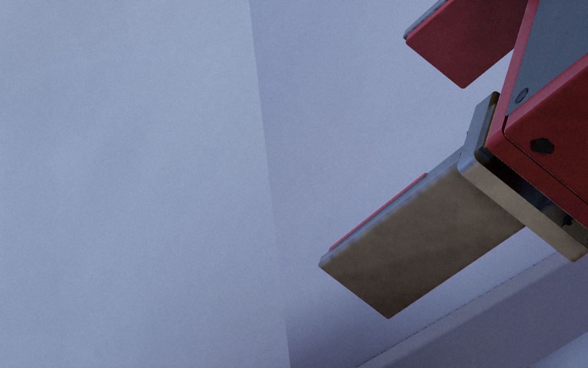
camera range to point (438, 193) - 502 millimetres
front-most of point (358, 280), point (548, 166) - point (548, 166)
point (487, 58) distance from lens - 599 millimetres
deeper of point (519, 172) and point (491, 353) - point (491, 353)
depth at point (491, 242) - 508 millimetres
